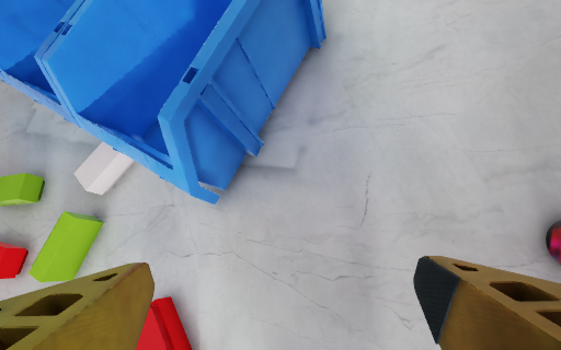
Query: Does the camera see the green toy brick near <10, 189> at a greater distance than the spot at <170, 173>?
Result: Yep.
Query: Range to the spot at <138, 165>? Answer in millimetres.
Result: 297 millimetres.
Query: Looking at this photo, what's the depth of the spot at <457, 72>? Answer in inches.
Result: 9.0 inches.
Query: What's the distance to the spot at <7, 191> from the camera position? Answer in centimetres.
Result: 30.8 centimetres.
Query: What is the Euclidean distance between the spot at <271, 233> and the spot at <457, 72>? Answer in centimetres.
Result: 21.3 centimetres.
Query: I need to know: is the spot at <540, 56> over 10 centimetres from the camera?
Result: Yep.
